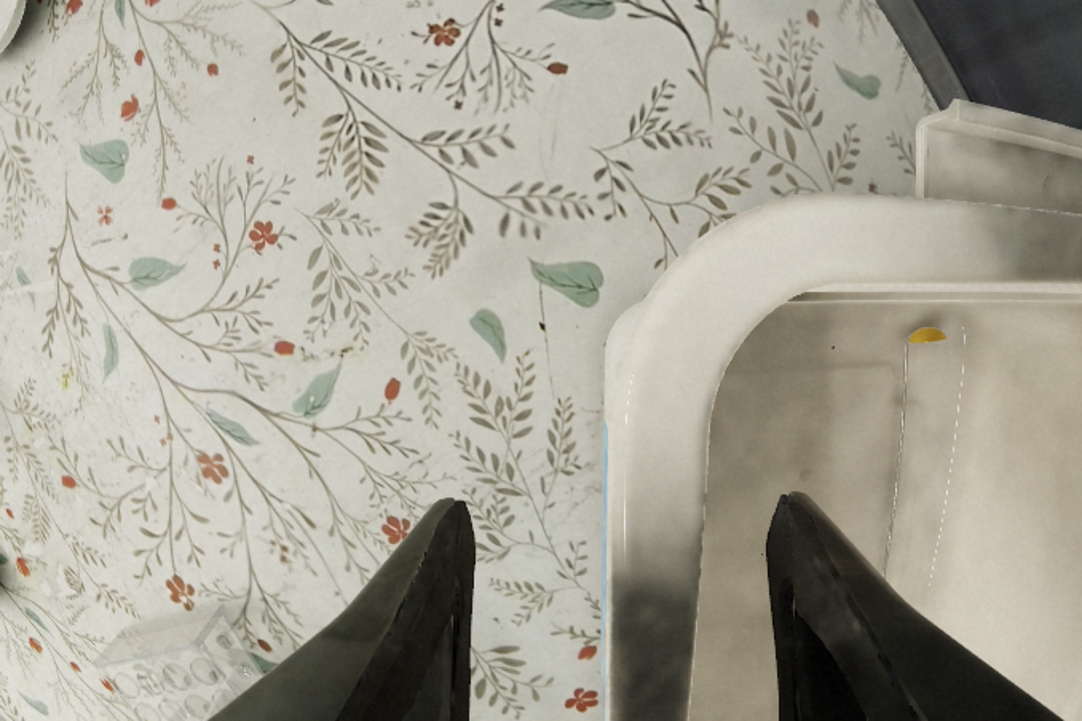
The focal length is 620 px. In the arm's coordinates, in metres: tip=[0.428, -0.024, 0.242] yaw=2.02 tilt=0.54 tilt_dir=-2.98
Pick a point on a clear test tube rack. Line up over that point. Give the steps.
Clear test tube rack: at (152, 654)
Spot straight below the gripper: (553, 368)
Offset right in the image ≈ -0.196 m
Offset up in the image ≈ -0.125 m
Image right, in the arm's axes = (cos(yaw), sin(yaw)) = (cos(2.02), sin(2.02)) = (-0.434, 0.901)
Image up, in the arm's axes = (-sin(yaw), cos(yaw)) = (-0.901, -0.434)
Move = offset right × image right + offset up × image up = -0.196 × (-0.434, 0.901) + (-0.125) × (-0.901, -0.434) = (0.198, -0.122) m
New position = tip + move = (0.428, -0.024) + (0.198, -0.122) = (0.626, -0.146) m
Length of the move = √(0.198² + (-0.122)²) = 0.233 m
Already lined up (within 0.02 m)? 0.233 ≥ 0.02, so no
